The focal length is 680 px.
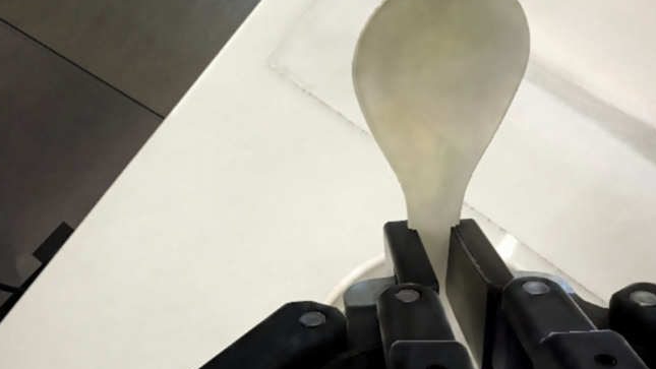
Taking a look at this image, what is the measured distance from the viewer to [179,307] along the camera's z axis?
32.1 cm

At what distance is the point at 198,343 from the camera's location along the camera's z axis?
31.5cm

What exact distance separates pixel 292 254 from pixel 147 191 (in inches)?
3.16

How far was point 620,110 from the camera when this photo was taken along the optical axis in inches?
13.83

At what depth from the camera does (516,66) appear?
0.490 ft

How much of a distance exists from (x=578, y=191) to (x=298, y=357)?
259 millimetres

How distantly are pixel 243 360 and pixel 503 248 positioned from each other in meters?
0.242

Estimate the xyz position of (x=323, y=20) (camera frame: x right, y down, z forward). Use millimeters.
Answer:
(-2, -89, 372)

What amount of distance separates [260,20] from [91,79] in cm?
106.9

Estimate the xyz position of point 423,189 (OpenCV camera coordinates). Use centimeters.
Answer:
(2.3, 0.1, 16.0)

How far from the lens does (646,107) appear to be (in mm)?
349

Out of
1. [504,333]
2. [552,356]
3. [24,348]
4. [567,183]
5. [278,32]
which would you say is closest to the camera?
[552,356]

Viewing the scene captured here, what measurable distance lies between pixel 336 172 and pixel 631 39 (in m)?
0.177

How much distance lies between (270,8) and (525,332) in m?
0.300

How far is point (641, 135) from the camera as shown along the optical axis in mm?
348

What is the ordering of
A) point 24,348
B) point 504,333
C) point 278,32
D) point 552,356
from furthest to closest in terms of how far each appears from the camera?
point 278,32 > point 24,348 > point 504,333 > point 552,356

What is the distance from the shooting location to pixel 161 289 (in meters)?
0.324

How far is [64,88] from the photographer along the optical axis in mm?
1343

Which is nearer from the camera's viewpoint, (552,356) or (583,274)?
(552,356)

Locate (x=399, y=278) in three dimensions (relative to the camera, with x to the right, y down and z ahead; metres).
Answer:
(0.015, 0.020, 0.141)

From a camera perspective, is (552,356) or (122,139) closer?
(552,356)

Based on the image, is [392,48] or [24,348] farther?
[24,348]

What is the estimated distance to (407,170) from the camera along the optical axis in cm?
15.8
